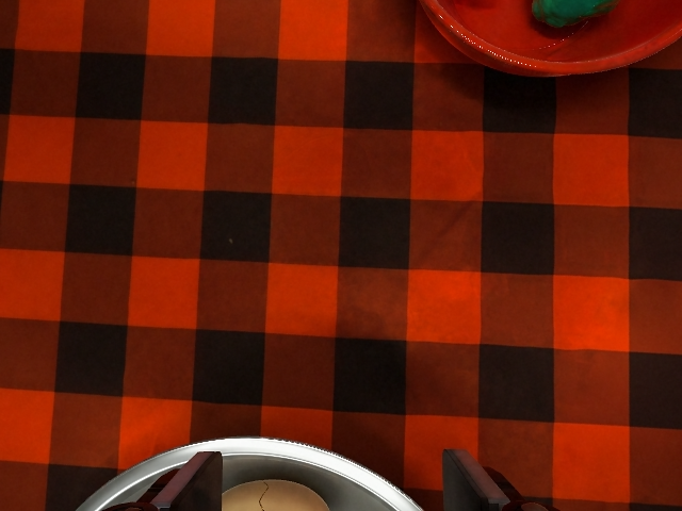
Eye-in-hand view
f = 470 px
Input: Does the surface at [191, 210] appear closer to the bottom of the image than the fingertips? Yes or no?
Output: no
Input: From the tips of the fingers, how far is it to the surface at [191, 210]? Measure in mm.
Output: about 180 millimetres
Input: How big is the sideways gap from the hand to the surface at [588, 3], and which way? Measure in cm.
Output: 12.6 centimetres to the right
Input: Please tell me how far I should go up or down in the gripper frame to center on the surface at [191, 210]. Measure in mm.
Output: 103 millimetres up
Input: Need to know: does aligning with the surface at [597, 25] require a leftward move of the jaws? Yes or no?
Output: no
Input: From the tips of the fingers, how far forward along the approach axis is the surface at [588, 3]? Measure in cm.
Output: about 7.6 centimetres
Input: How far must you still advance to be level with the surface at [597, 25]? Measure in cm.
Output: about 10.4 centimetres
